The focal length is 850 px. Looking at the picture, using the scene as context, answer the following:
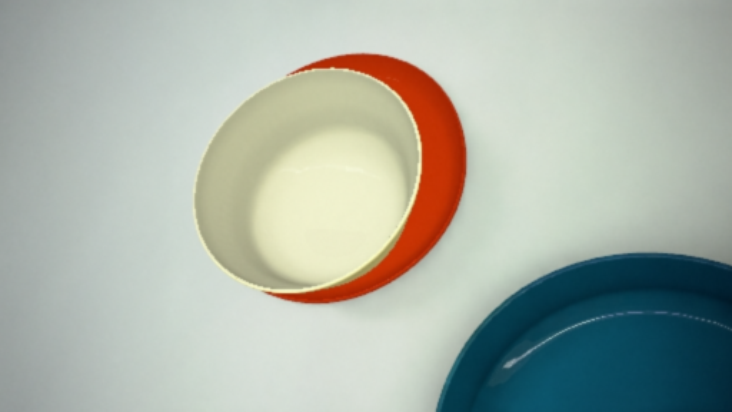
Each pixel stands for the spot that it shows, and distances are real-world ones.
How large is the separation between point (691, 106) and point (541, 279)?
8.7cm

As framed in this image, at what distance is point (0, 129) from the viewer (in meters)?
0.40

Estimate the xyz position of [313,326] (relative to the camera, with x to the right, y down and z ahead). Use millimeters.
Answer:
(-18, 42, 295)

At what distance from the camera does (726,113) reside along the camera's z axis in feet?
0.90

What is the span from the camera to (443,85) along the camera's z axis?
32.0 cm

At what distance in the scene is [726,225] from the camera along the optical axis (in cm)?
25.8

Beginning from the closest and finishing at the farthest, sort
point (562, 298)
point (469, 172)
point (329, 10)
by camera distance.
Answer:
point (562, 298) → point (469, 172) → point (329, 10)

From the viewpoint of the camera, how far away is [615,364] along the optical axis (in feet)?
0.82

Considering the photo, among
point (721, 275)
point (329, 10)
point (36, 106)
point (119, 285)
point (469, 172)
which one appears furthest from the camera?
point (36, 106)

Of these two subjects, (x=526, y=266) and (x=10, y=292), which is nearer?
(x=526, y=266)

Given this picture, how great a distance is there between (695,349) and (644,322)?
0.02 metres

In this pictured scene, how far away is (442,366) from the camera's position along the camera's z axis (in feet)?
0.89

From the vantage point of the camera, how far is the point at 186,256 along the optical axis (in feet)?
1.08

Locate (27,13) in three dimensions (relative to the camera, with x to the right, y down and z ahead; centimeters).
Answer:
(-17.3, -9.8, 43.4)

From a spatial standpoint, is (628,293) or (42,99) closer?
(628,293)

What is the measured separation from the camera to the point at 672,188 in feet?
0.89

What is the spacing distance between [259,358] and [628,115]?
0.15 m

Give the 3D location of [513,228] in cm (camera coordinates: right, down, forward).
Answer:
(4.9, 0.7, 28.4)

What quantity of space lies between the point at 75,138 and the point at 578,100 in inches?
8.71

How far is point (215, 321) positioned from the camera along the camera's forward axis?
31.1 centimetres

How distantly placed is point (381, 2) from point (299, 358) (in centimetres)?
15.1

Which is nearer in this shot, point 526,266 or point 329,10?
point 526,266

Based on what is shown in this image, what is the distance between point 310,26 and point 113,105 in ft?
0.32
